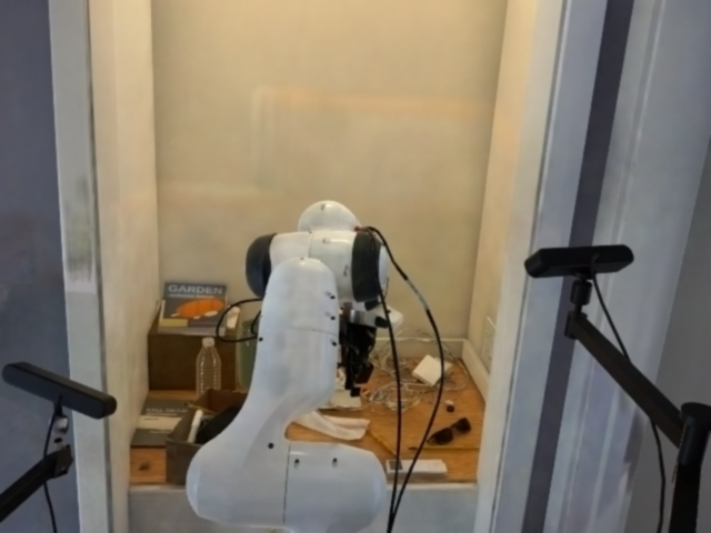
From the viewpoint of this photo, the crumpled white paper at pixel x=346, y=432 is 1.74m away.
Looking through the camera, the clear plastic bottle at pixel x=208, y=361 is about 1.76m away.
In this image, the depth of the white rectangular adapter at pixel x=432, y=375 is roughly 1.99m.
Between the white rectangular adapter at pixel x=432, y=375 and the crumpled white paper at pixel x=346, y=432, the distance is 0.35m.
Comparing pixel x=121, y=484 and pixel x=347, y=192, the smaller distance from the camera belongs to pixel x=121, y=484.
Of the two, pixel x=618, y=128 and pixel x=162, y=319, the one nearest the camera is pixel x=618, y=128.
The direct distance between the clear plastic bottle at pixel x=208, y=361 and pixel x=121, y=484 works out to 0.39m.
From the lens, pixel x=509, y=94 is about 1.84m away.
